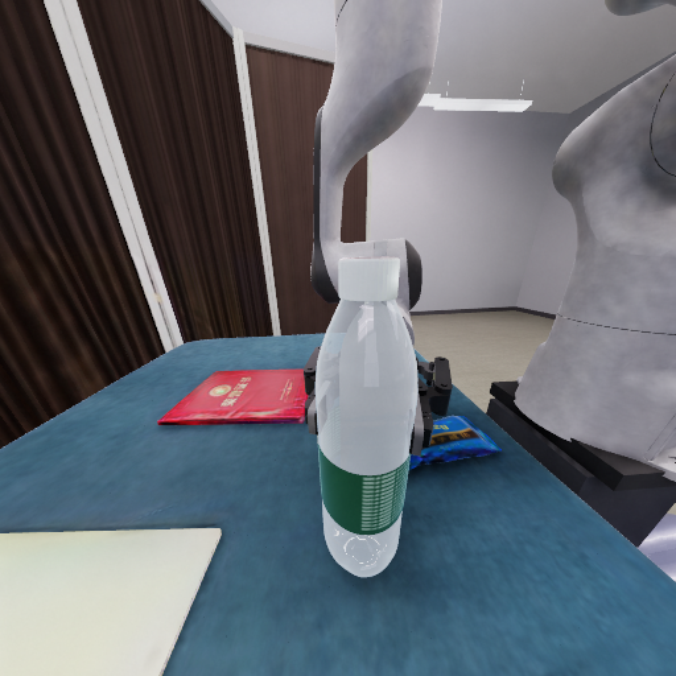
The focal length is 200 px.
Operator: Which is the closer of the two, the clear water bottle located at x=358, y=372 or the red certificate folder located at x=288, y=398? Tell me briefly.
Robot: The clear water bottle is nearer the lens.
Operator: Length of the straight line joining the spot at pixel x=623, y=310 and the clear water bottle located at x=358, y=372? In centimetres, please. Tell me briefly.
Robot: Roughly 30.3 centimetres in a straight line.
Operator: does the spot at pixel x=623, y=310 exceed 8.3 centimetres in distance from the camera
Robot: Yes.
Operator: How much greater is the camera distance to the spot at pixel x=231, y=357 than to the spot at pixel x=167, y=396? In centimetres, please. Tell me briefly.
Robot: It's 15.8 centimetres deeper.
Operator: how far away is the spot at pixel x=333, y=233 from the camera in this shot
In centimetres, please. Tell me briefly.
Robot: Around 31.3 centimetres.
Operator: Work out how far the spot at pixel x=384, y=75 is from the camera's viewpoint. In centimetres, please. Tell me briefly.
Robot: Roughly 20.6 centimetres.
